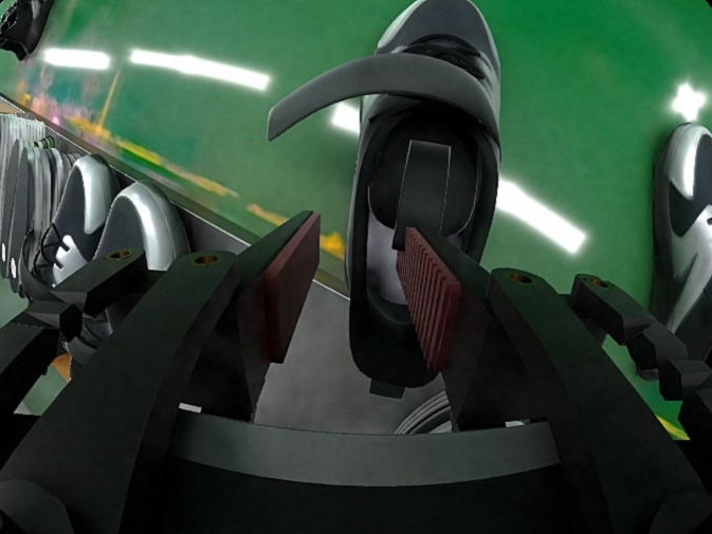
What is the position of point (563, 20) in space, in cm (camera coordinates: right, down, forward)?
(17.2, -20.6, 15.3)

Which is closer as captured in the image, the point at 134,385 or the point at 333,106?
the point at 134,385

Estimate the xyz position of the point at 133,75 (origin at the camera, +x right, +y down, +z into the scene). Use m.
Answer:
(-0.251, -0.218, 0.234)

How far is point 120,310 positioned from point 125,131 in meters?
0.338

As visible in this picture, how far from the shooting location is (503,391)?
4.7 cm

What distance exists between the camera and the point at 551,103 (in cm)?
17.6

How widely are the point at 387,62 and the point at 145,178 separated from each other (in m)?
0.269

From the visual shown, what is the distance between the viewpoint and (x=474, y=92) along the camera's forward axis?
0.302 ft

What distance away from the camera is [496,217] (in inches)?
8.05

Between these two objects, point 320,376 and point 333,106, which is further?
point 320,376

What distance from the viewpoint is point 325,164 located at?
220 millimetres

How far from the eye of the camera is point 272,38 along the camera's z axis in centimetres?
20.3

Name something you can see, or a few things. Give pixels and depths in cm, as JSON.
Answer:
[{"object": "black grey sneaker", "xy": [435, 152], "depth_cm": 10.6}]

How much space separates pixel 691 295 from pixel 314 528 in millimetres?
283

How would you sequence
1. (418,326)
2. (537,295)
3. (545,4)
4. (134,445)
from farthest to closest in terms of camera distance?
(545,4), (418,326), (537,295), (134,445)

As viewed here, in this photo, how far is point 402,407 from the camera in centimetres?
22.7

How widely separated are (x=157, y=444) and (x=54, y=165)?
0.387 meters

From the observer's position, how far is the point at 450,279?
0.059 meters
